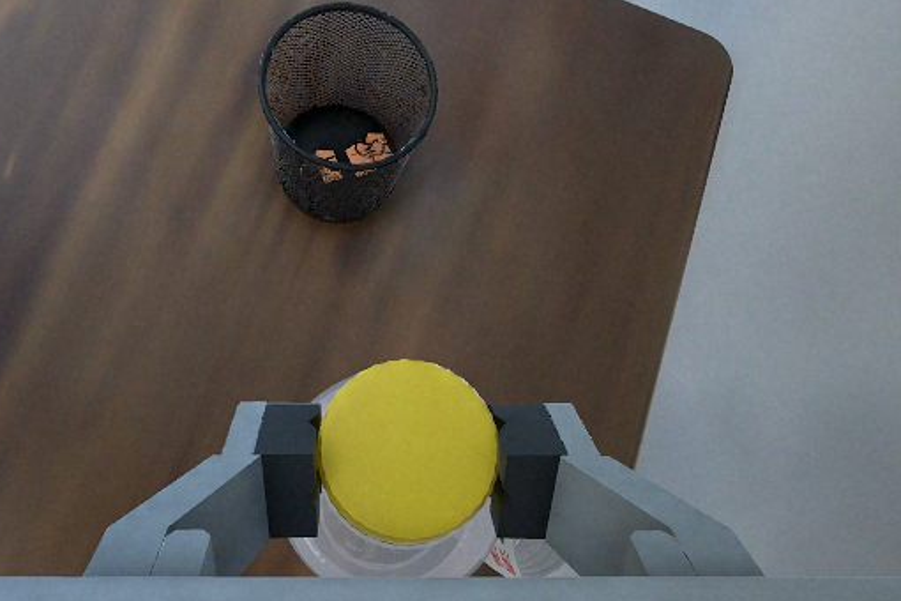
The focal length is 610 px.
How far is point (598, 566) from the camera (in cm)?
9.2
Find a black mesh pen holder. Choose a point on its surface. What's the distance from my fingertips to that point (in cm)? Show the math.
Where the fingertips would meet: pixel (402, 429), depth ≈ 11.5 cm
Black mesh pen holder: pixel (324, 122), depth ≈ 40.5 cm
Forward = object depth − fingertip depth = 40.5 − 11.5 = 29.0 cm
Right of the fingertips ≈ -3.5 cm
Down from the fingertips ≈ -16.1 cm
Total distance = √(forward² + right² + down²) = √(29.0² + (-3.5)² + (-16.1)²) = 33.4 cm
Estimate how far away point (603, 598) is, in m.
0.060
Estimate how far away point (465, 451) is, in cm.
9.9
